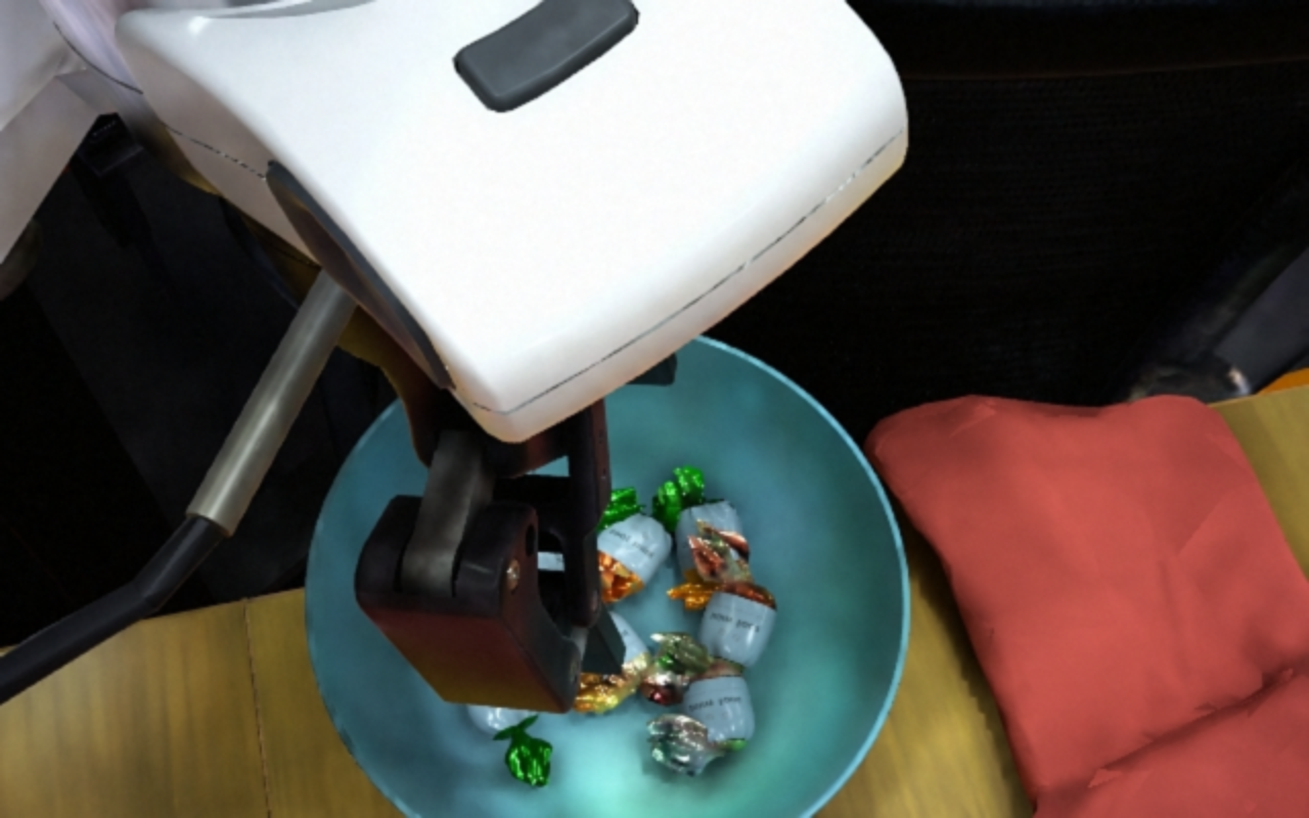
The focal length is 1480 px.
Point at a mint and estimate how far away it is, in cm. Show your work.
Location: (731, 637)
Edge pixels: (696, 674), (745, 542)
Size in the image = √((745 - 696)² + (674 - 542)²) = 141 px
Physical size ≈ 4.6 cm
Distance = focal length · physical size / size in the image = 1480 · 4.6 / 141 = 48.3 cm
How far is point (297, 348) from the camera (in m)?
0.207
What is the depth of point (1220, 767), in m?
0.448
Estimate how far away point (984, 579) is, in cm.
47.2
